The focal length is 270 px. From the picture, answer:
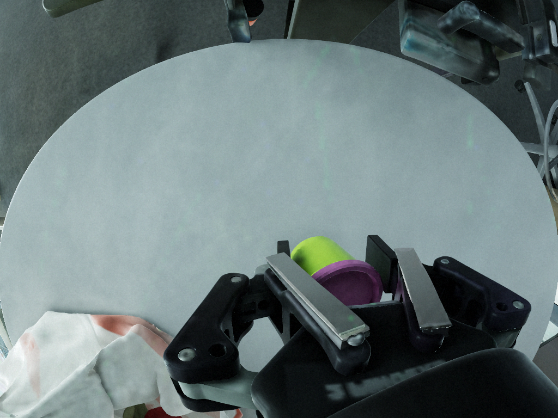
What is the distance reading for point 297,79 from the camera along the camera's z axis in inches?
7.45

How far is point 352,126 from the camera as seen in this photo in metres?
0.199

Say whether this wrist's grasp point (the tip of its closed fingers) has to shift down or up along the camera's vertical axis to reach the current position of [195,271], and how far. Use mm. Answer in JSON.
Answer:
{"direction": "down", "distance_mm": 29}

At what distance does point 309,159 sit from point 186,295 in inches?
6.42

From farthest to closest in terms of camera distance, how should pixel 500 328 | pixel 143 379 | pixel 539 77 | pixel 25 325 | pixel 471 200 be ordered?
pixel 25 325, pixel 471 200, pixel 143 379, pixel 539 77, pixel 500 328

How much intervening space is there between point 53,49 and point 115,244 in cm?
129.0

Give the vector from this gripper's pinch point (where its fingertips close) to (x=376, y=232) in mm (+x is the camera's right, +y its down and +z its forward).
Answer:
(54, -6, 51)

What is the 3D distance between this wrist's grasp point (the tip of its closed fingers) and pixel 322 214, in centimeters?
5.1

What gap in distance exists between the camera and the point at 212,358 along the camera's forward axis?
2.65 inches

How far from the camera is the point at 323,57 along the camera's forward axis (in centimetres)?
18.5

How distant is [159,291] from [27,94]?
138.6 cm

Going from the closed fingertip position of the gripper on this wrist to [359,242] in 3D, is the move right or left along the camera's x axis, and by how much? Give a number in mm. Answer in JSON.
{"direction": "right", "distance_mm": 38}

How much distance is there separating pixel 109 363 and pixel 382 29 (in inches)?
46.82

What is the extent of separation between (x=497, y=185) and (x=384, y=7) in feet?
0.710

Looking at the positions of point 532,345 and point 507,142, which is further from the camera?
point 532,345

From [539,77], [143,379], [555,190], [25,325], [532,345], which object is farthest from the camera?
[555,190]

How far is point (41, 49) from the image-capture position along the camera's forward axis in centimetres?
74.1

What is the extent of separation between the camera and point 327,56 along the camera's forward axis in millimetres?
185

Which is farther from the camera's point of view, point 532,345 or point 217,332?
point 532,345

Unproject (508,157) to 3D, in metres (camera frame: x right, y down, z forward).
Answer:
(0.246, -0.056, 0.208)

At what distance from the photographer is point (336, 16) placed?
9.98 inches

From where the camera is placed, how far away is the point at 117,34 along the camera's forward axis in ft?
2.542

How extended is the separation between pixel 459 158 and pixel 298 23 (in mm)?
272

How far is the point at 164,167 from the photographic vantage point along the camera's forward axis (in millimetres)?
202

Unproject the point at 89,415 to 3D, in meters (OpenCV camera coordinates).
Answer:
(-0.149, 0.162, 0.126)

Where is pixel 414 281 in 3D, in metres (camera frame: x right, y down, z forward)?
(0.050, 0.027, 0.088)

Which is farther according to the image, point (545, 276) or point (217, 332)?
point (545, 276)
